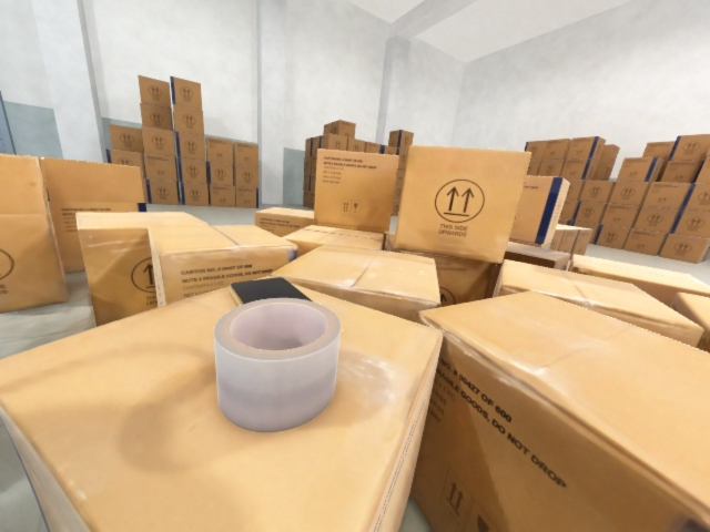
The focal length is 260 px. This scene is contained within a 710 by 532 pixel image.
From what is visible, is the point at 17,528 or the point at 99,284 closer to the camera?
the point at 17,528

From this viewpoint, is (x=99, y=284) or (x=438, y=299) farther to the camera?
(x=99, y=284)

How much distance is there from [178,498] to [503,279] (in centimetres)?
68.8

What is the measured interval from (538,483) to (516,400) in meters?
0.08

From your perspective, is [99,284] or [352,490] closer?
[352,490]

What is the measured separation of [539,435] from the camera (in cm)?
26.2

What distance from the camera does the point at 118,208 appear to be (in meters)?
1.27

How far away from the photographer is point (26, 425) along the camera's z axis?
18.1cm

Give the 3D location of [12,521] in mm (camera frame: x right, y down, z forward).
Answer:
(-485, 363, 375)

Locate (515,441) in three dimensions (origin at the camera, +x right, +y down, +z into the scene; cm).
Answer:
(17.3, 19.0, 28.5)

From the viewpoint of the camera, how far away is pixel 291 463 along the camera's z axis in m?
0.17

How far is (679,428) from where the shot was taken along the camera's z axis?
0.24 meters

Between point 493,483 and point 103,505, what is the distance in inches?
14.40

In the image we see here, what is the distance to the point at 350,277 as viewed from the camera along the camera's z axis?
21.94 inches

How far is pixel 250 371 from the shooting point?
176mm

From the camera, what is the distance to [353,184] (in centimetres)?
109.6

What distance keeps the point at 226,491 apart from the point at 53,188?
1558mm
